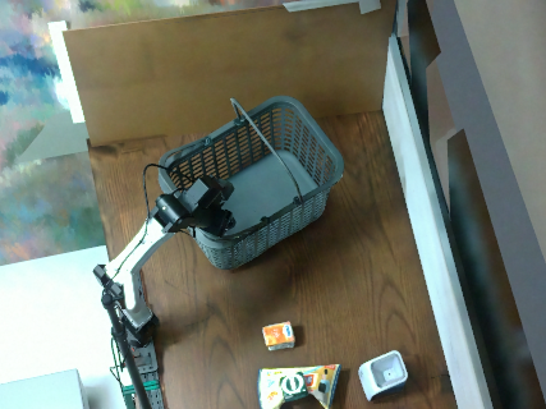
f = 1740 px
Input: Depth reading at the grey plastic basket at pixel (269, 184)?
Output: 4.71 m
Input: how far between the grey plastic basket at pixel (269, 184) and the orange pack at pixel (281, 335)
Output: 0.45 m
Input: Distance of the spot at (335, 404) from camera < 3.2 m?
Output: no
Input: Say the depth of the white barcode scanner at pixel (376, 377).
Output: 4.43 m
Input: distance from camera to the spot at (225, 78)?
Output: 4.57 m
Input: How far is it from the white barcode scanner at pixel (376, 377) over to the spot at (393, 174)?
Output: 0.62 m
